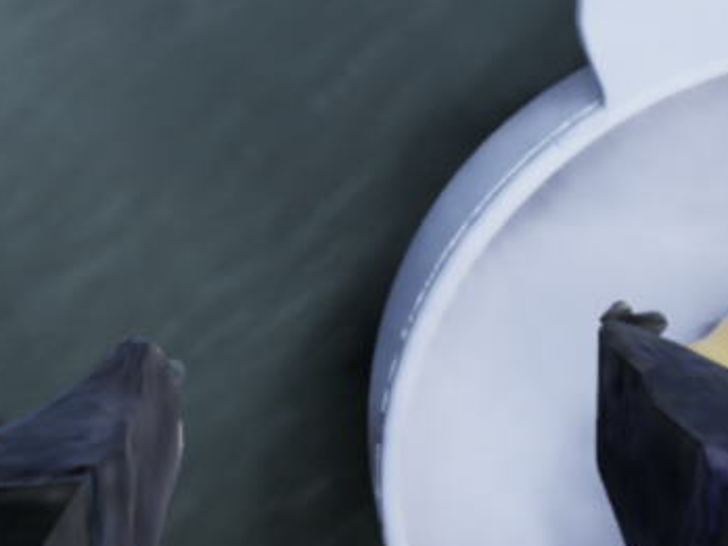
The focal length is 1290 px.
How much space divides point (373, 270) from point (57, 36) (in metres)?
0.066

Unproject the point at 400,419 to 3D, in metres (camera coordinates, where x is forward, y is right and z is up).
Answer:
(0.173, 0.005, -0.019)

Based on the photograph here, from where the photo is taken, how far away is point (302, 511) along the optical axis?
238 mm

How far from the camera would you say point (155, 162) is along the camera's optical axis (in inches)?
8.36

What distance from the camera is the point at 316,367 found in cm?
22.8

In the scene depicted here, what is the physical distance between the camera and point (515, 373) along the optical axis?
22.8 centimetres

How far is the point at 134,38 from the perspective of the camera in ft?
0.673

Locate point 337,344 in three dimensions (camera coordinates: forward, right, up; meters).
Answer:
(0.227, -0.005, -0.012)

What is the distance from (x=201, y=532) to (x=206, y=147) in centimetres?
7.2

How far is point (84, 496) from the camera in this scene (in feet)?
0.301

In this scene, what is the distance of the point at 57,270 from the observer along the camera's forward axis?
0.712 feet

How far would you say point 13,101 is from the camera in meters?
0.206

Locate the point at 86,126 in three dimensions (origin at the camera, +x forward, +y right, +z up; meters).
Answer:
(0.209, -0.045, 0.024)

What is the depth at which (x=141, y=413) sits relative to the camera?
104 millimetres
